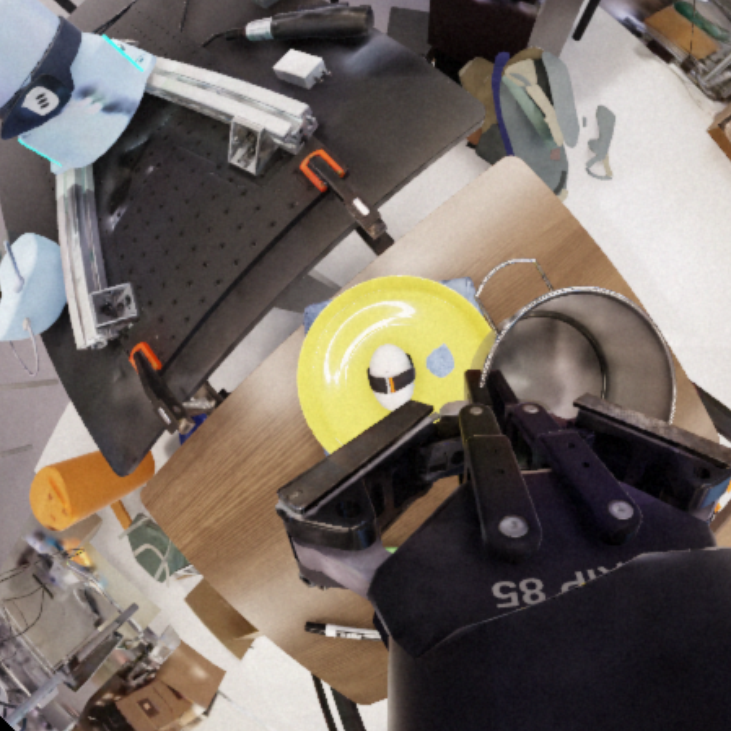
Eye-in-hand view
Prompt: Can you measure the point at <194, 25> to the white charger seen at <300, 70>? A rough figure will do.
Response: 27 centimeters.

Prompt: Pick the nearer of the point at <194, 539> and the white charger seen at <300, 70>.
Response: The white charger seen at <300, 70>.

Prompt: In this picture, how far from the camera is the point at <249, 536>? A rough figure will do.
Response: 40 centimeters.

